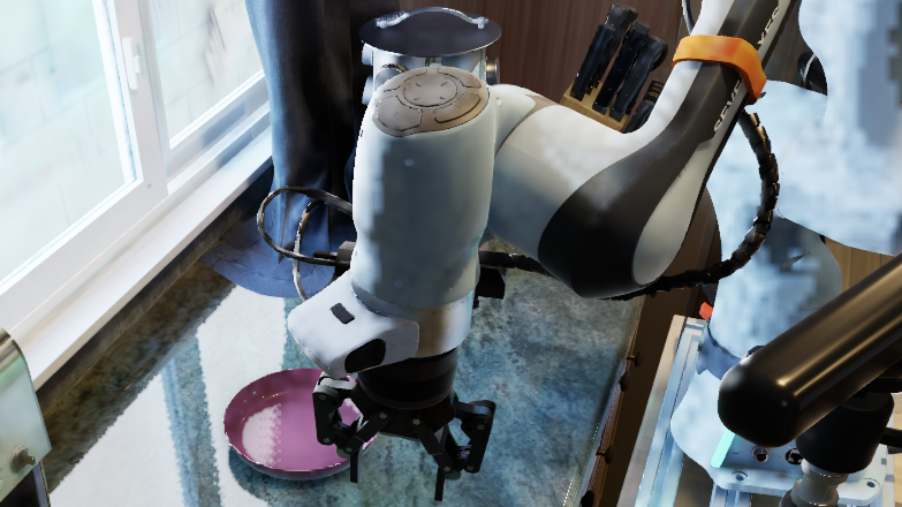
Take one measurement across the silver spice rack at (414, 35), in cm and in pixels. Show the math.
Real span ~ 16.9 cm
Edge pixels: (366, 45), (500, 35)
Span in pixels = sqrt((500 - 366)**2 + (45 - 35)**2) = 134 px
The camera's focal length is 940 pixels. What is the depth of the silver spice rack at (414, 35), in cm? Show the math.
Depth = focal length * real span / span in pixels = 940 * 16.9 / 134 = 118.6 cm
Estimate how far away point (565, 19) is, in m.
1.530
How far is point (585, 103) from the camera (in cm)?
132.3
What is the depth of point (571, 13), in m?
1.520
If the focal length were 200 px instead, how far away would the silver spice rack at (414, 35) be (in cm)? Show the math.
Depth = focal length * real span / span in pixels = 200 * 16.9 / 134 = 25.2 cm
